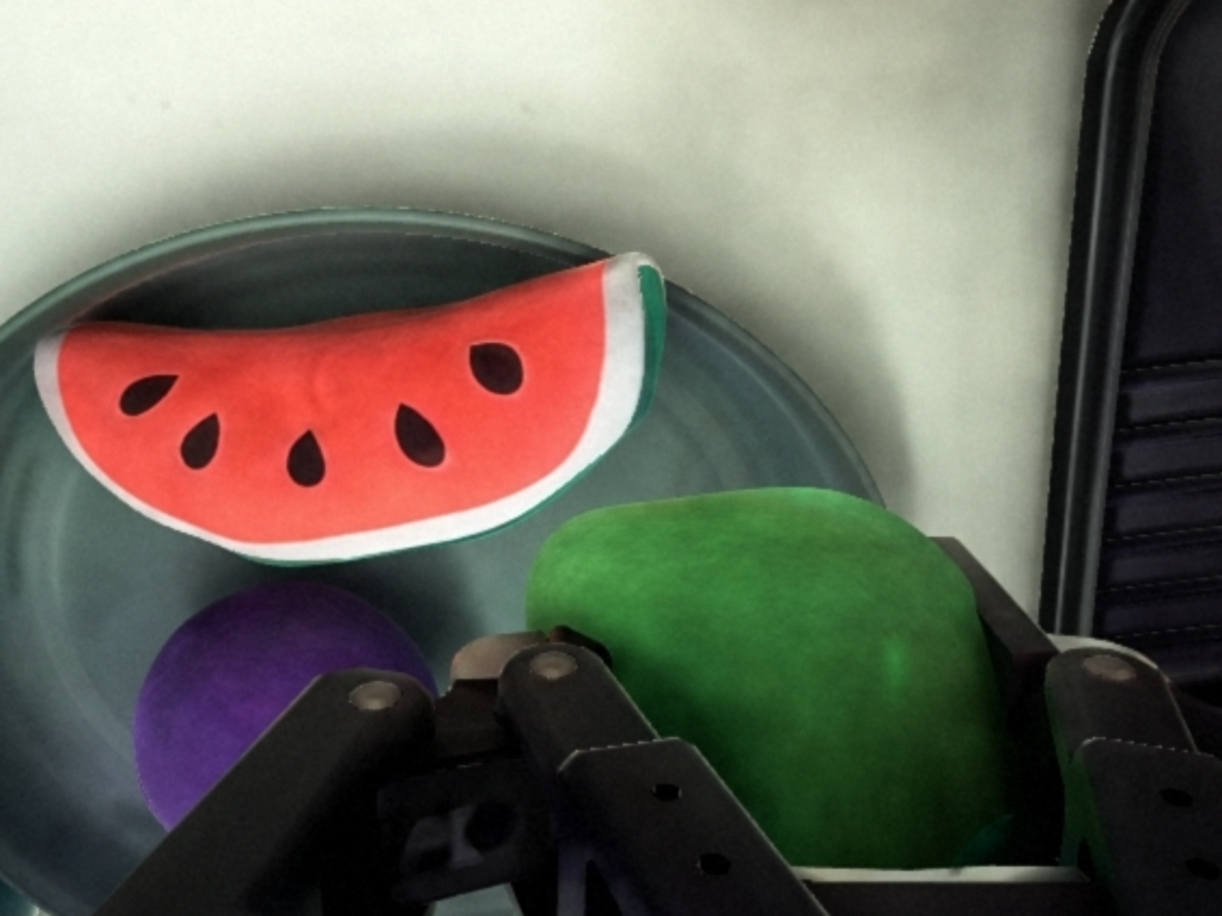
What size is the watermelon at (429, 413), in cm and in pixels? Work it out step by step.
Real span ≈ 12.1 cm
Edge pixels: (77, 459), (654, 385)
Span in pixels = √((654 − 77)² + (459 − 385)²) = 582 px
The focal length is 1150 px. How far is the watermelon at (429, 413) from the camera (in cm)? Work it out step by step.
Distance from the camera = focal length × real span ÷ span in pixels = 1150 × 12.1 ÷ 582 = 23.9 cm
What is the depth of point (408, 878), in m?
0.115
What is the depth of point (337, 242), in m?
0.254
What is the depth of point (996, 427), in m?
0.295
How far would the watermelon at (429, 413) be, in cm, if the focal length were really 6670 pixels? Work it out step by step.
Distance from the camera = focal length × real span ÷ span in pixels = 6670 × 12.1 ÷ 582 = 138.7 cm
